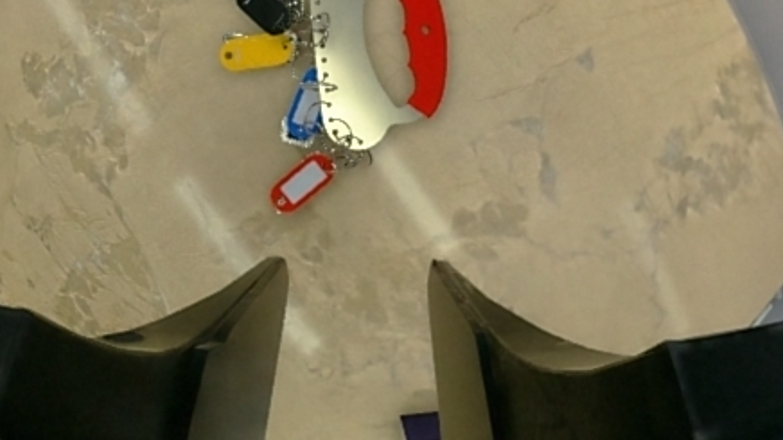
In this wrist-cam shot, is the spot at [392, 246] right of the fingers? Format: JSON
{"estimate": true}
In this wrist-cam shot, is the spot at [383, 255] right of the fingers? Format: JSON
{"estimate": true}
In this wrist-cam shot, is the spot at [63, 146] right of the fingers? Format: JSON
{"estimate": false}
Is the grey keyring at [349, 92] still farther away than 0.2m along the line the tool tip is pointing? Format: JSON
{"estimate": false}
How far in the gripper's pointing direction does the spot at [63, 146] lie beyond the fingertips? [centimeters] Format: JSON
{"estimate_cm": 14.1}
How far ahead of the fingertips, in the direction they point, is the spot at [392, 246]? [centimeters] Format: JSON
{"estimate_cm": 11.0}
